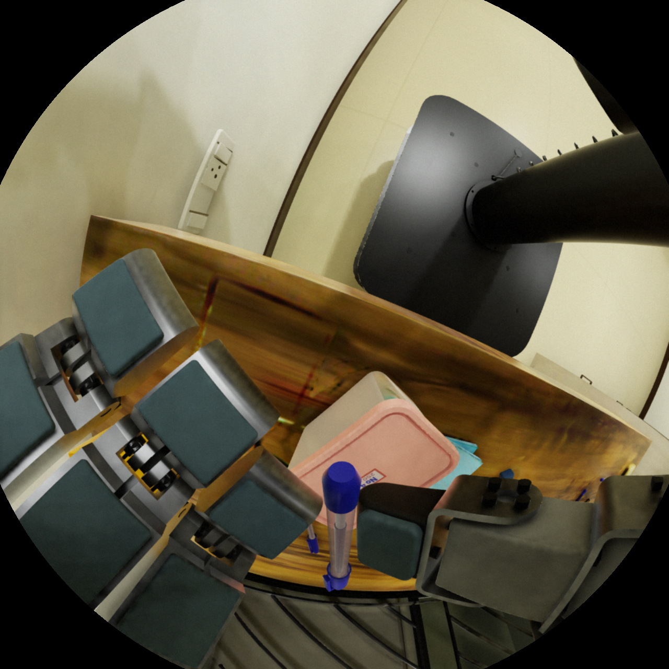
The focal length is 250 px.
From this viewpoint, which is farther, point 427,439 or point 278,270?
point 278,270

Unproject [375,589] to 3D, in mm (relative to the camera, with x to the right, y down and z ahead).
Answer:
(89, 550, 341)

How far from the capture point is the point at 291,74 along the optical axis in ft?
1.163

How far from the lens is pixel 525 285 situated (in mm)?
559

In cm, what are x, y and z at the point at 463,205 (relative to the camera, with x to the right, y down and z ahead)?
(31.9, -31.8, 51.1)

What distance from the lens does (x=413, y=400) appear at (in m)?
0.203

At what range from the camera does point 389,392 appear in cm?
14.6

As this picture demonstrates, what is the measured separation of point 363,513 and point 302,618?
67.6 cm

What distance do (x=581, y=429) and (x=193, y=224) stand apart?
69.8 cm

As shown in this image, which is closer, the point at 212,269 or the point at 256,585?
the point at 212,269

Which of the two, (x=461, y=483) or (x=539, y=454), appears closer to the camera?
(x=461, y=483)

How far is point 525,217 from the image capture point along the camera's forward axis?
1.090 feet

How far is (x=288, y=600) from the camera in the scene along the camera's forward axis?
35.6cm

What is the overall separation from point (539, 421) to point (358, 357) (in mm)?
236

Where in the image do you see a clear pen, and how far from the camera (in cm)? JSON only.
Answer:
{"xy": [340, 476], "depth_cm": 4.8}

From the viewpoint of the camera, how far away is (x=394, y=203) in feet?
1.697

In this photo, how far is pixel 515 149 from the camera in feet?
1.468

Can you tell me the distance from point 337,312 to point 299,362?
0.161 ft
